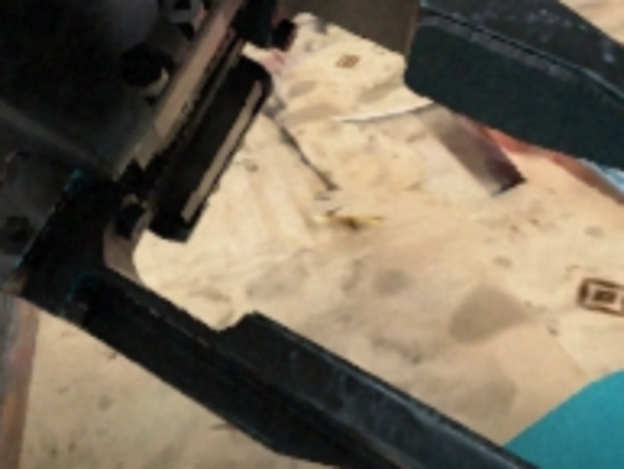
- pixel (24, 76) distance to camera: 3.8 in
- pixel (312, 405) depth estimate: 4.2 in
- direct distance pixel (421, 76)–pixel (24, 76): 2.6 in
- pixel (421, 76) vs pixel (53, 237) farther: pixel (421, 76)
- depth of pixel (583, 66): 4.5 in
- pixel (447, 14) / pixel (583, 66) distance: 0.8 in
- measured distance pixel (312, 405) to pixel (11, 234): 1.8 in
